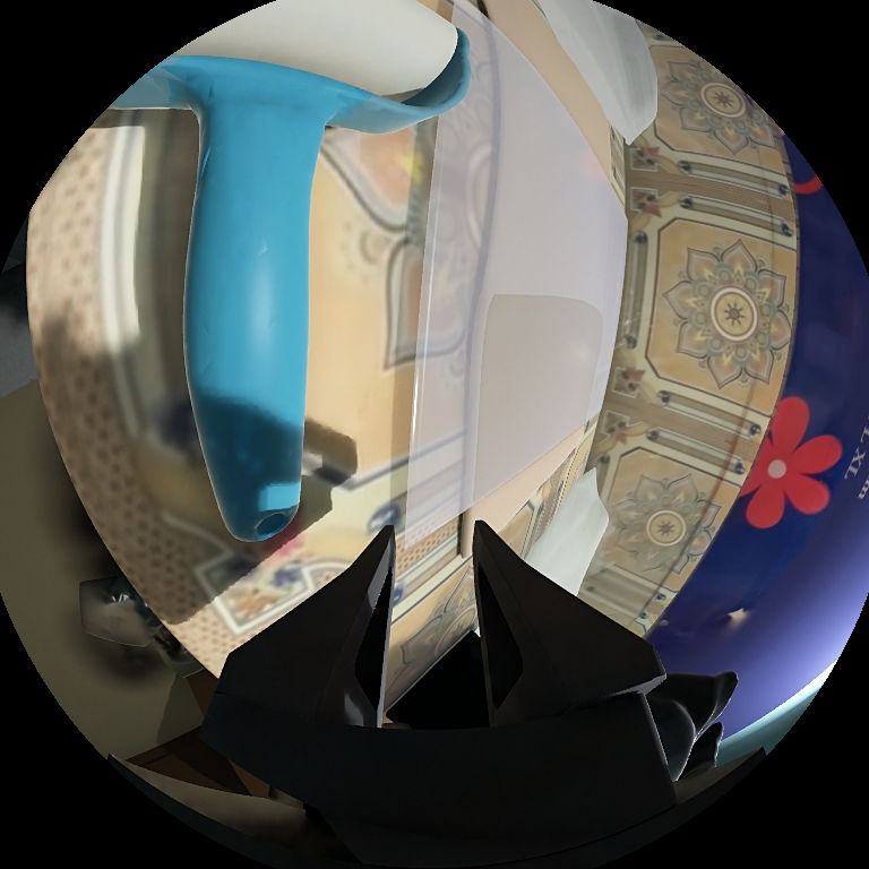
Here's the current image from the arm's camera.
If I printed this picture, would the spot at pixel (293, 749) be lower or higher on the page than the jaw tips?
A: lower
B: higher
A
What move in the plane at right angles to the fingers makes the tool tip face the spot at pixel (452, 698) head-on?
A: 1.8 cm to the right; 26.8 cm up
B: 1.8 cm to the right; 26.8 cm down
B
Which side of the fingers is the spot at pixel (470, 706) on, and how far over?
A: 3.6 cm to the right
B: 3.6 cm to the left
A
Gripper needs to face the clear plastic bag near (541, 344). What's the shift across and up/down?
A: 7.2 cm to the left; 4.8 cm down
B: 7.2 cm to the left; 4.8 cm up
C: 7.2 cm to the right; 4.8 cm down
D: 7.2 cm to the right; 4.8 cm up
D
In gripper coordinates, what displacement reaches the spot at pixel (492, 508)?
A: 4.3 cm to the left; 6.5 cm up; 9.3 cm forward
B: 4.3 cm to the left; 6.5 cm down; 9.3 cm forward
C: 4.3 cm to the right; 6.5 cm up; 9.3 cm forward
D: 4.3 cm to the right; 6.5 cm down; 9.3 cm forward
D
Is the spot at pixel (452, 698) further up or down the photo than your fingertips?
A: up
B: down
B
